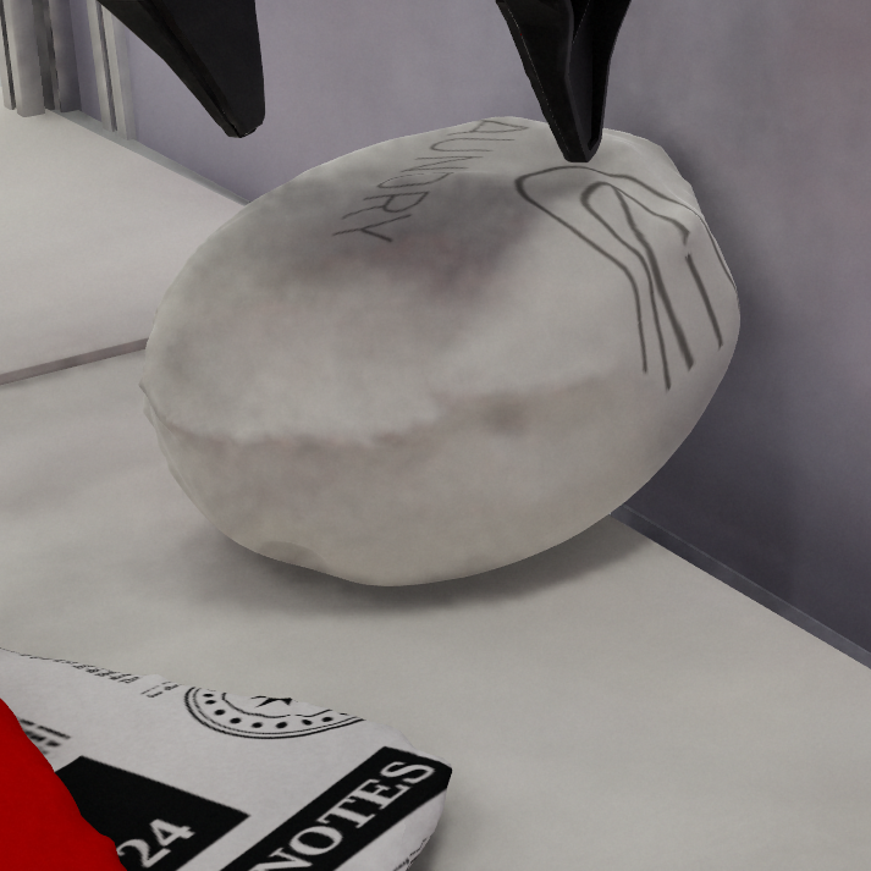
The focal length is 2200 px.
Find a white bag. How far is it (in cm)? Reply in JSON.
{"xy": [478, 362], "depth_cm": 53.1}
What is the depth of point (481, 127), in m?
0.623
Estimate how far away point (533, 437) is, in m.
0.545
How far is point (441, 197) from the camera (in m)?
0.565
